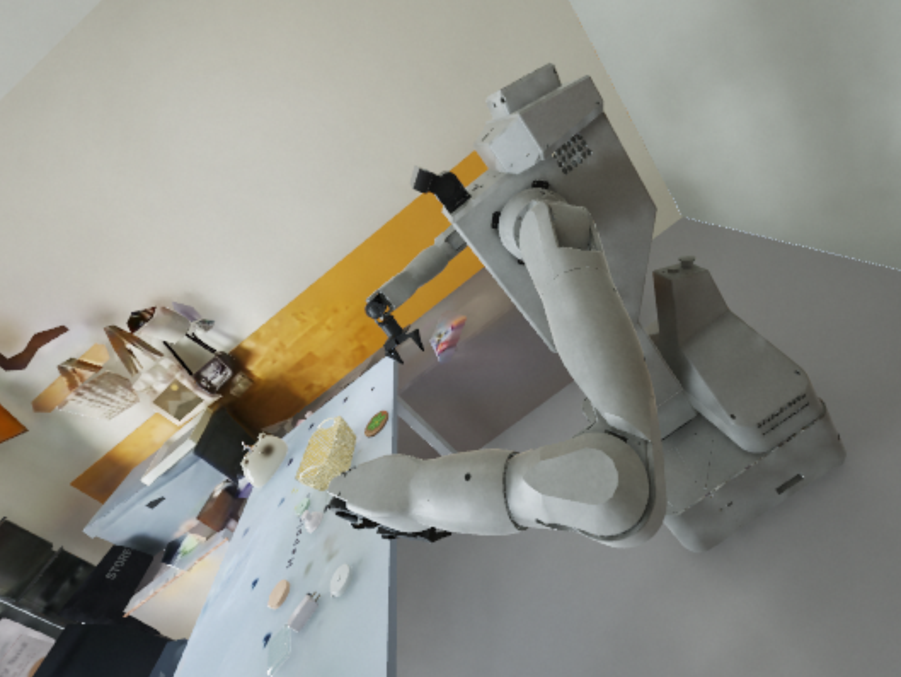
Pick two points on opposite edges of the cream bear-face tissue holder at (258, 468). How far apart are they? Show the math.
Actual span: about 18.1 cm
Edge pixels: (264, 433), (264, 483)
Span in the image = 483 - 433 = 50 px
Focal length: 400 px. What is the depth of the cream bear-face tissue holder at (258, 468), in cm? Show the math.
Depth = focal length * actual span / span in the image = 400 * 18.1 / 50 = 144.8 cm
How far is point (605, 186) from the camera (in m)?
0.852
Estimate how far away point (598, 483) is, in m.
0.427
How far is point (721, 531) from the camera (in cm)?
103.4
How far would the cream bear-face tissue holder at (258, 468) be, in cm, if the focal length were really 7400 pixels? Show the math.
Depth = focal length * actual span / span in the image = 7400 * 18.1 / 50 = 2678.8 cm
